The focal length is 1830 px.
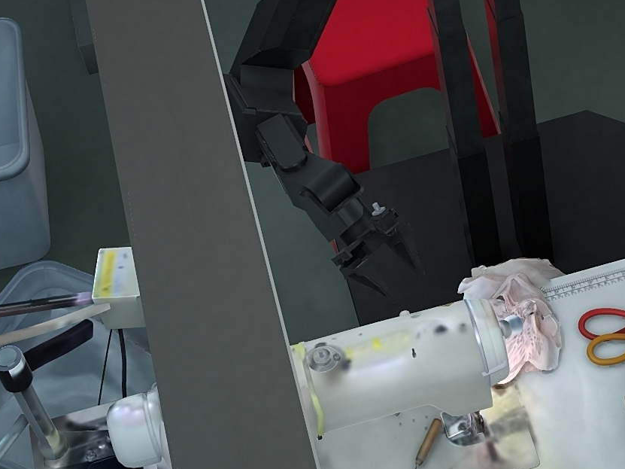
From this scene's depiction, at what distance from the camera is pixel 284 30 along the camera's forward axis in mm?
2634

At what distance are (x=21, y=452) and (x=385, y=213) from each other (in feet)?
3.920

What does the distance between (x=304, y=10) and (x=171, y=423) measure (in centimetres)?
160.2

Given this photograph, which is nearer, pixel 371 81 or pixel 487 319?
pixel 487 319

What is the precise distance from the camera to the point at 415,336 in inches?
92.84

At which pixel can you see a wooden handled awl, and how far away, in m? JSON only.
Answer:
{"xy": [436, 425], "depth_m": 2.535}

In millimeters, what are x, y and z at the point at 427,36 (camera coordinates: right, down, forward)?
(219, -376, 3464)

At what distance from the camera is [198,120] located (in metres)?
1.212

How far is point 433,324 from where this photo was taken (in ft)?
7.746

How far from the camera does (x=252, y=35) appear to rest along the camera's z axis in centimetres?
271.5

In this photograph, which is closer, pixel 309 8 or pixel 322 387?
pixel 322 387

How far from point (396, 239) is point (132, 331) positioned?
96.1 centimetres

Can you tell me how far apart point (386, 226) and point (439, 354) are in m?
0.210

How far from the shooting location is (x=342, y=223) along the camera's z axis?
2517 mm

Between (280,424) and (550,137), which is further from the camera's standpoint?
(550,137)

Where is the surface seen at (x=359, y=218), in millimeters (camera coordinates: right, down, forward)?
(64, -22, 2519)

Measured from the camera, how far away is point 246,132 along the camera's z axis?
2.684m

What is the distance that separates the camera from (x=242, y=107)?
2.677 metres
